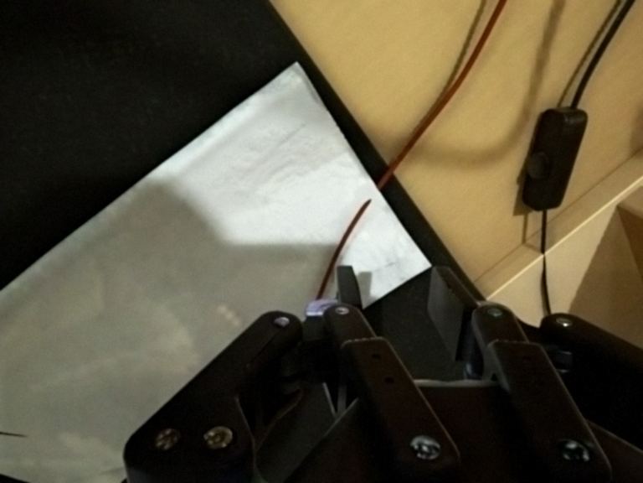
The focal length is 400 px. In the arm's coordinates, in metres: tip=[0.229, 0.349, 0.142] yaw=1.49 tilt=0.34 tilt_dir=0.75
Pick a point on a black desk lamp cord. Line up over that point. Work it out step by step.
Black desk lamp cord: at (609, 36)
Where the gripper would land: (345, 219)
Offset right in the picture ≈ 0.135 m
Offset up in the picture ≈ 0.089 m
Picture right, in the arm's axes = (cos(yaw), sin(yaw)) = (cos(1.49), sin(1.49)) = (0.081, 0.997)
Picture up, in the arm's axes = (-sin(yaw), cos(yaw)) = (-0.997, 0.081)
Move = offset right × picture right + offset up × picture up = 0.135 × (0.081, 0.997) + 0.089 × (-0.997, 0.081) = (-0.078, 0.142) m
Goal = tip + move = (0.229, 0.349) + (-0.078, 0.142) = (0.151, 0.491) m
Distance to move = √((-0.078)² + 0.142²) = 0.162 m
Lined up before the move (within 0.02 m)? 0.162 ≥ 0.02, so no
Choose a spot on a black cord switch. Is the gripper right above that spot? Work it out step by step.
Black cord switch: at (556, 138)
Where the gripper would land: (345, 219)
Offset right in the picture ≈ 0.115 m
Offset up in the picture ≈ 0.040 m
Picture right, in the arm's axes = (cos(yaw), sin(yaw)) = (cos(1.49), sin(1.49)) = (0.081, 0.997)
Picture up, in the arm's axes = (-sin(yaw), cos(yaw)) = (-0.997, 0.081)
Move = offset right × picture right + offset up × picture up = 0.115 × (0.081, 0.997) + 0.040 × (-0.997, 0.081) = (-0.031, 0.118) m
Goal = tip + move = (0.229, 0.349) + (-0.031, 0.118) = (0.198, 0.467) m
Distance to move = √((-0.031)² + 0.118²) = 0.122 m
Lined up (within 0.02 m)? 0.122 ≥ 0.02, so no
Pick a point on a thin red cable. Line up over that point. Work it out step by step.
Thin red cable: at (496, 12)
Where the gripper would land: (345, 219)
Offset right in the picture ≈ 0.060 m
Offset up in the picture ≈ 0.099 m
Picture right, in the arm's axes = (cos(yaw), sin(yaw)) = (cos(1.49), sin(1.49)) = (0.081, 0.997)
Picture up, in the arm's axes = (-sin(yaw), cos(yaw)) = (-0.997, 0.081)
Move = offset right × picture right + offset up × picture up = 0.060 × (0.081, 0.997) + 0.099 × (-0.997, 0.081) = (-0.094, 0.068) m
Goal = tip + move = (0.229, 0.349) + (-0.094, 0.068) = (0.135, 0.417) m
Distance to move = √((-0.094)² + 0.068²) = 0.116 m
Lined up before the move (within 0.02 m)? 0.116 ≥ 0.02, so no
